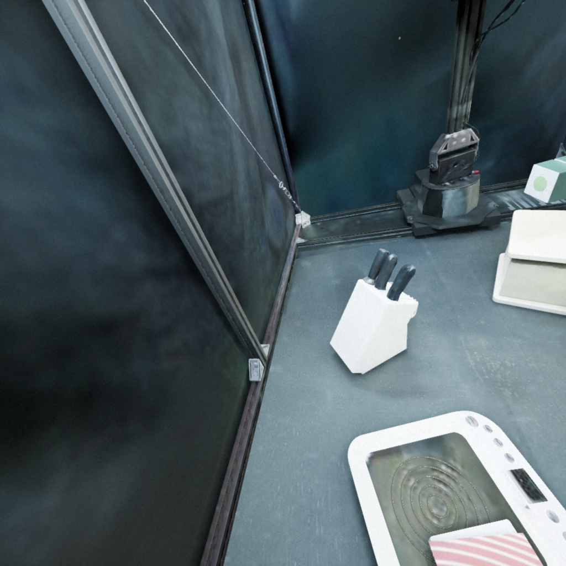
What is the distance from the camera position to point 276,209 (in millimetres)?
702

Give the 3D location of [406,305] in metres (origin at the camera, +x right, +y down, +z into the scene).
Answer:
(0.179, 0.032, 0.359)

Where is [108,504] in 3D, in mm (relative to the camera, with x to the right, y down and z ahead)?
(-138, 175, 195)

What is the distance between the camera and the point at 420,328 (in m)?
0.45

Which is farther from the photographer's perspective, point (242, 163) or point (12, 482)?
point (242, 163)

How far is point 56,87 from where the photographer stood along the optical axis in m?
0.19

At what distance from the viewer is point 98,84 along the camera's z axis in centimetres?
20.8

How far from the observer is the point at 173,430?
266 mm

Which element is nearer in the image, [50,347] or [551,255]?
[50,347]

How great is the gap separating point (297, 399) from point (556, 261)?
43.8 cm

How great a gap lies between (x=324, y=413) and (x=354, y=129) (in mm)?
744

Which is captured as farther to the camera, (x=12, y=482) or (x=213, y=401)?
(x=213, y=401)

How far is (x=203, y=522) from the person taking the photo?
0.30m

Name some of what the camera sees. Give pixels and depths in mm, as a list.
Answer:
- black handled knife (394,288): 342 mm
- white knife block (379,324): 357 mm

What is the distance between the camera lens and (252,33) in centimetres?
60.7

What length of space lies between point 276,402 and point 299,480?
113 millimetres

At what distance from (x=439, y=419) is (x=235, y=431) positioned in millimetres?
290

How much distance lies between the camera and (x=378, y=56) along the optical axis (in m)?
0.64
